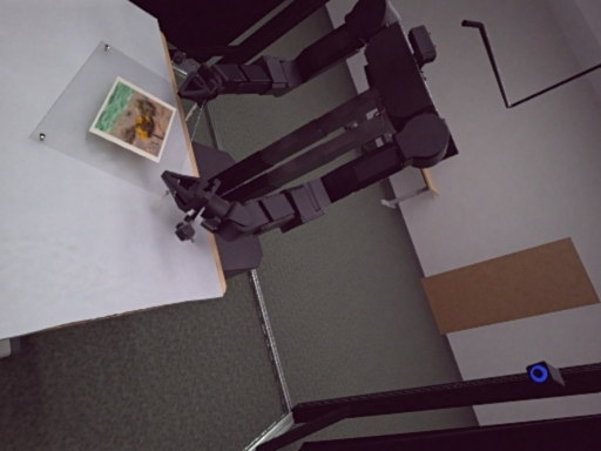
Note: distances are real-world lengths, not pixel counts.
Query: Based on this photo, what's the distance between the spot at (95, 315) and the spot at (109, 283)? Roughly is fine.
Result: 6 cm
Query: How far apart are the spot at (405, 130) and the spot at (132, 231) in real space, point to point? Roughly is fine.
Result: 69 cm
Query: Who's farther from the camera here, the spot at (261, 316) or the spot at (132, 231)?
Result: the spot at (261, 316)
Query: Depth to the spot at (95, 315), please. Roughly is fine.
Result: 56 cm
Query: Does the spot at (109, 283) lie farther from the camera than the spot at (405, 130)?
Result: no
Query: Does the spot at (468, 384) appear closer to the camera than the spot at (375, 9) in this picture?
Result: no
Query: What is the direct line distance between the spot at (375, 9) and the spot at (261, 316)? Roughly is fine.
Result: 149 cm
